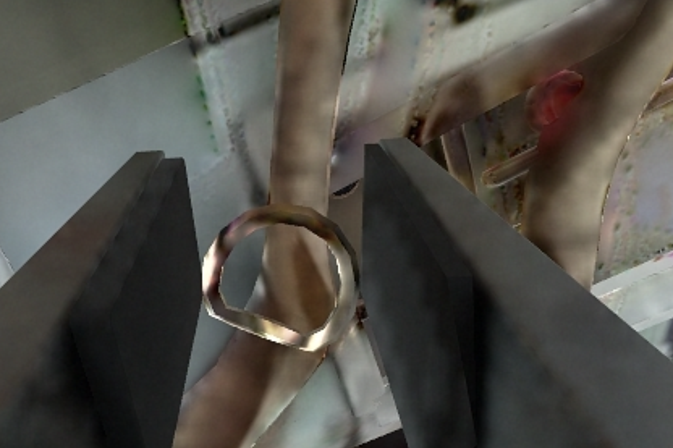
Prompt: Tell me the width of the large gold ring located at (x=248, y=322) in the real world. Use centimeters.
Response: 2.5 centimeters.

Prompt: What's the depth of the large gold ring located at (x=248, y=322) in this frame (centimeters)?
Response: 8.3 centimeters.

